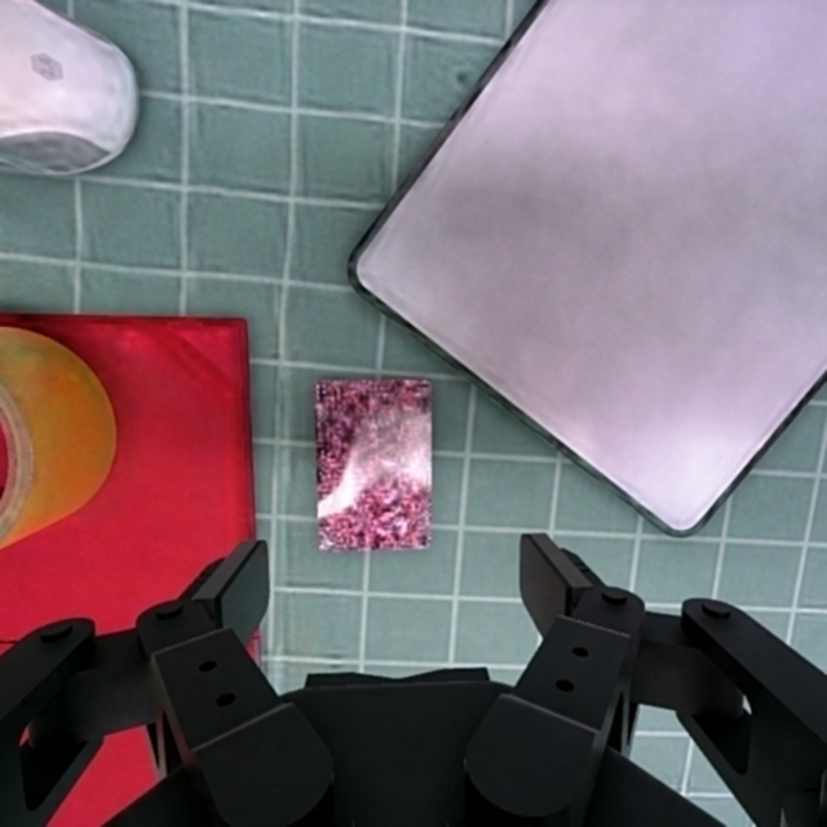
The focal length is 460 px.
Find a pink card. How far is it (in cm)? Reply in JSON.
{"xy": [376, 425], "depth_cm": 22.7}
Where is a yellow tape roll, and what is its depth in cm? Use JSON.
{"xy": [63, 461], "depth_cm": 18.3}
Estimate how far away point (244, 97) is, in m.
0.207
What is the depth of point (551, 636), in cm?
7.7
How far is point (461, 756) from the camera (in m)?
0.061
